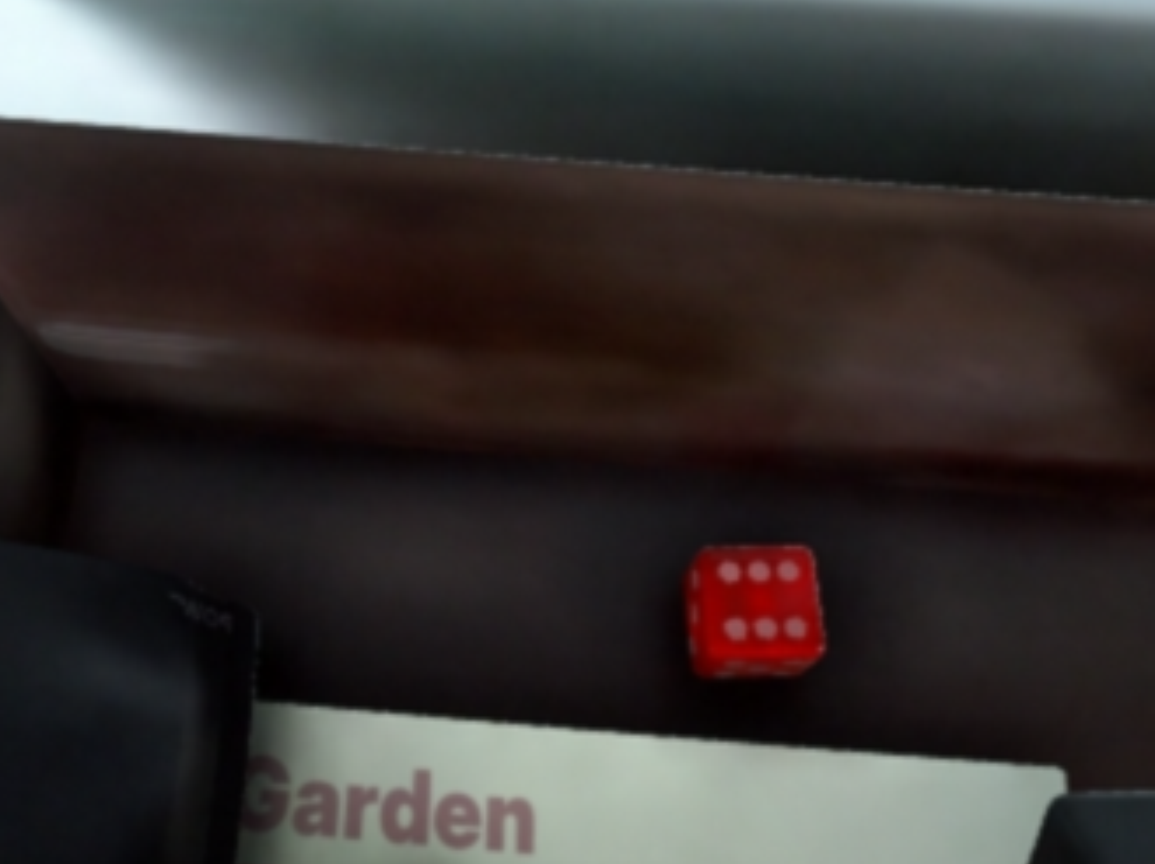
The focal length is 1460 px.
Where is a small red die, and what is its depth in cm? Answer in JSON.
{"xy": [778, 627], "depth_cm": 17.5}
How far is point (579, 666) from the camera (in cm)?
18.7
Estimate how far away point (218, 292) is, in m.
0.19
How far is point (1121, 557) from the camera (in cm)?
19.3
